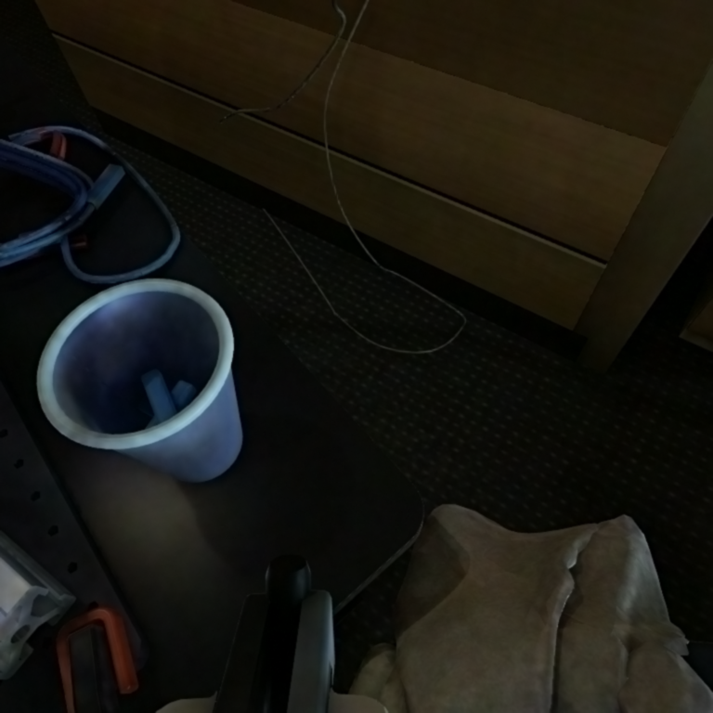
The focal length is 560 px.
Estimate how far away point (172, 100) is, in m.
1.29
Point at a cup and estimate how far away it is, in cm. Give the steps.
Position in the image: (99, 349)
Opposite edges: (52, 334), (236, 401)
Span in the image = sqrt((236 - 52)**2 + (401 - 334)**2) = 196 px
True span ~ 9.0 cm
Distance = focal length * true span / span in the image = 560 * 9.0 / 196 = 25.7 cm
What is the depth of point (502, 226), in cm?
98.7
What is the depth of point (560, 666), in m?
0.28
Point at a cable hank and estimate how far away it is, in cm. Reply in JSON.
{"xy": [14, 150], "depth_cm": 41.8}
